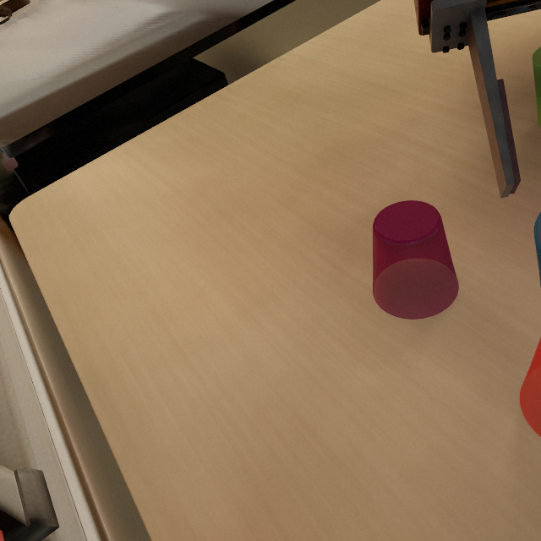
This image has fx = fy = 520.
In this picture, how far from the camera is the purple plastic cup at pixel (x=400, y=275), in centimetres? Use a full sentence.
The photo places the purple plastic cup at pixel (x=400, y=275) at a depth of 43.3 cm.
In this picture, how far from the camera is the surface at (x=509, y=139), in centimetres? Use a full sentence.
The photo places the surface at (x=509, y=139) at a depth of 25.1 cm.
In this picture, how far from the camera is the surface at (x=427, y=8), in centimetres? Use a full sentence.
The photo places the surface at (x=427, y=8) at a depth of 28.3 cm.
